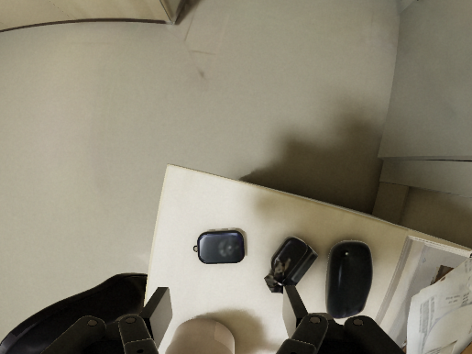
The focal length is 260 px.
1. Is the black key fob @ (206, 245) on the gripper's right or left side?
left
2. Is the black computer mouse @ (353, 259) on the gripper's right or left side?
right
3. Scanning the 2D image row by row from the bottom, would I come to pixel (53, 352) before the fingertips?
yes
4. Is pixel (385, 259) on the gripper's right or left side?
right
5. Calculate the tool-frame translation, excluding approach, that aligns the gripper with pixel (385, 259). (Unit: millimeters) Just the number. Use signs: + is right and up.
(206, -38)
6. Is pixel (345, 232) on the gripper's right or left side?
right
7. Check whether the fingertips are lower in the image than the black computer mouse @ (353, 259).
yes
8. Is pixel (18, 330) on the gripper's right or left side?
left
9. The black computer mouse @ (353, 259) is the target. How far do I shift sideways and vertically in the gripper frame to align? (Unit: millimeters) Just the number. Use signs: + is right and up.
(142, -25)
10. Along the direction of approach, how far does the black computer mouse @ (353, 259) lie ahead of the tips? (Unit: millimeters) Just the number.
127
